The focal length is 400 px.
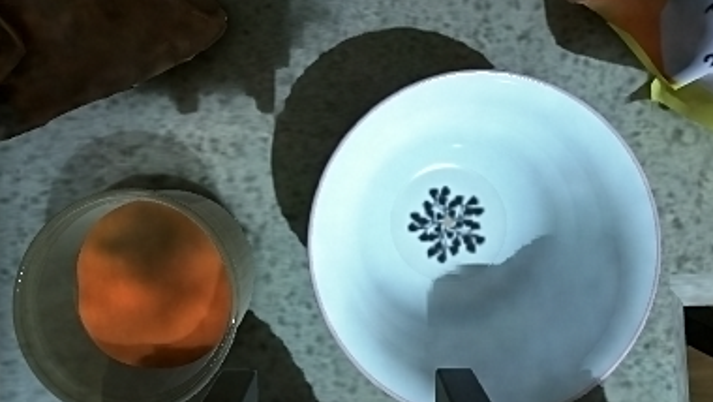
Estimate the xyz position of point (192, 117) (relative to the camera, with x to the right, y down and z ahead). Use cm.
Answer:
(-9.7, -5.1, 22.6)

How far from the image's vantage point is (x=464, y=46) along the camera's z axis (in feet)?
0.741

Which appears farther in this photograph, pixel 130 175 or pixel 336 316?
pixel 130 175

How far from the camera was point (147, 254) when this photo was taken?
212 mm

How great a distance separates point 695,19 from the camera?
0.511ft

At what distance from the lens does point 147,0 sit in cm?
18.9

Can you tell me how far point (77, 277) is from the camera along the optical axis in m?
0.214

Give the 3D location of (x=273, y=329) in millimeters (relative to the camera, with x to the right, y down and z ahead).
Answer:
(-49, 72, 241)

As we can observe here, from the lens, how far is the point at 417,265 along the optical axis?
0.232 meters

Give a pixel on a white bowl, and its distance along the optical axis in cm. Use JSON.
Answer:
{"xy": [458, 224], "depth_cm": 23.0}

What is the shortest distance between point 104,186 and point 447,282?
0.206 m

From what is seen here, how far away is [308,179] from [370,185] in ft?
0.131

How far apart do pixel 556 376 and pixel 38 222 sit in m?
0.282

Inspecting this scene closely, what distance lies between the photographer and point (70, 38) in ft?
0.580

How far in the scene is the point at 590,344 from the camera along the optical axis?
186 millimetres

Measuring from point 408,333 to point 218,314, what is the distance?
0.097 meters

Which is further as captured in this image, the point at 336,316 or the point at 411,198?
the point at 411,198

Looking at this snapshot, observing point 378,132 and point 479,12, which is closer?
point 378,132
